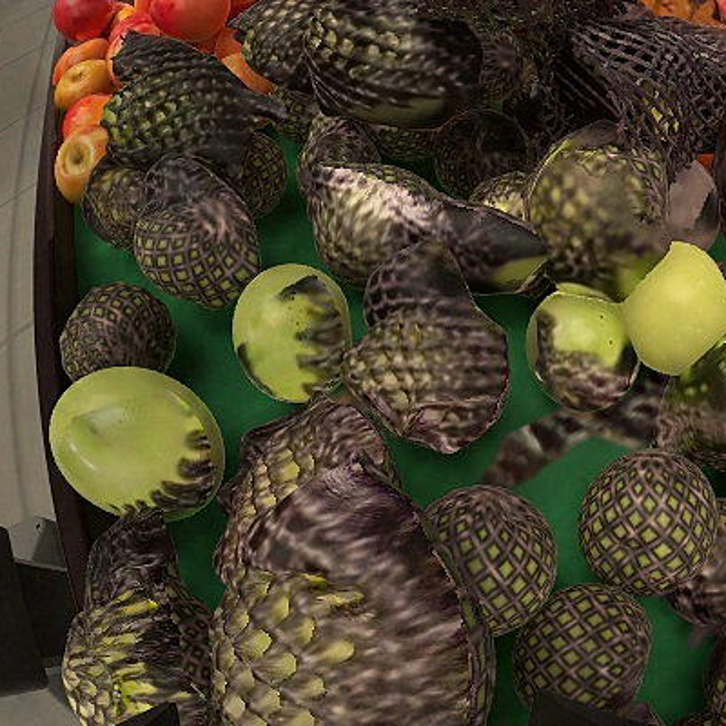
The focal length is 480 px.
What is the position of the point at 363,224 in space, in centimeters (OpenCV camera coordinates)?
(0.1, -7.6, 25.8)

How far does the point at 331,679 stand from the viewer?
0.09 m

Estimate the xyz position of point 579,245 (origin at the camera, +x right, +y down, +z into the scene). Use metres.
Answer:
(0.101, -0.055, 0.205)

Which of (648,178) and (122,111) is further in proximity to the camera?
(122,111)

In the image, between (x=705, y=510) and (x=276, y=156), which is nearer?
(x=705, y=510)

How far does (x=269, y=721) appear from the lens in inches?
3.44

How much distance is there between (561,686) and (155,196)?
1.034 ft

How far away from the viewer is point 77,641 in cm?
12.8

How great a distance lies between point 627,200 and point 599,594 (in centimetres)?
17.7

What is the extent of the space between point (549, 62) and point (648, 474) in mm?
233

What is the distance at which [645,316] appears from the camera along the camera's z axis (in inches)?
8.32

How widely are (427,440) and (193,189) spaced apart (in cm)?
18.1

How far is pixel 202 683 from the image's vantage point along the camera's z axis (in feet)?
0.43

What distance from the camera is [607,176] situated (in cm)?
19.0

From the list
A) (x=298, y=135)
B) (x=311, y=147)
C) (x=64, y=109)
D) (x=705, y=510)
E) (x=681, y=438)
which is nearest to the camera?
(x=705, y=510)

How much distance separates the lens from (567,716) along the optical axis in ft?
0.25

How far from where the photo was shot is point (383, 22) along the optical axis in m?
0.20
